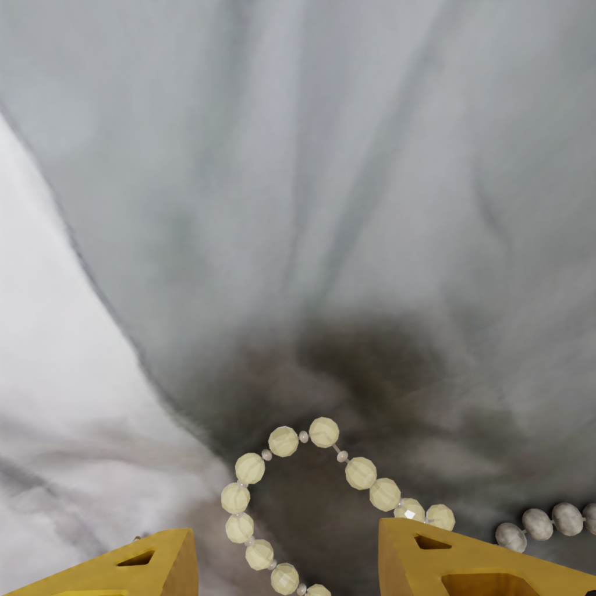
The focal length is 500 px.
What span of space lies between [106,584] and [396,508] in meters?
0.080

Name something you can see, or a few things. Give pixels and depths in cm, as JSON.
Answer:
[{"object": "yellow bead bracelet", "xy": [237, 498], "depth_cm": 12.8}, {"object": "grey bead bracelet", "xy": [567, 526], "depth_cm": 13.3}]

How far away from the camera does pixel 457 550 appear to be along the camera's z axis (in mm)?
71

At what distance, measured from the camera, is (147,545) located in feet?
0.251

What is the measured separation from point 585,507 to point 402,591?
9.7 centimetres

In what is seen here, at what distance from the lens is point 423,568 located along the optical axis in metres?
0.066

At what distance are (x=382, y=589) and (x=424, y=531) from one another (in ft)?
0.057

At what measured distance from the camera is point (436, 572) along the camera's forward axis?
65 mm

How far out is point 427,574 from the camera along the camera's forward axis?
0.212 feet

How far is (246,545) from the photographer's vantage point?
0.135 meters

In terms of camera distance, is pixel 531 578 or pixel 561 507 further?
pixel 561 507

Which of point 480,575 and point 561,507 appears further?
point 561,507

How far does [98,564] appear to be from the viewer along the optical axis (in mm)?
71

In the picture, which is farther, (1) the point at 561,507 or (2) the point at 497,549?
(1) the point at 561,507

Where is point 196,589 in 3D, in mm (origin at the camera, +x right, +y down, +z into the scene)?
(-18, 51, 86)

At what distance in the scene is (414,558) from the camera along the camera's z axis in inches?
2.72

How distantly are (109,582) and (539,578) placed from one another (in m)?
0.055

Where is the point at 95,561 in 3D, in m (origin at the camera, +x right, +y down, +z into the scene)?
(-0.029, 0.038, 0.072)
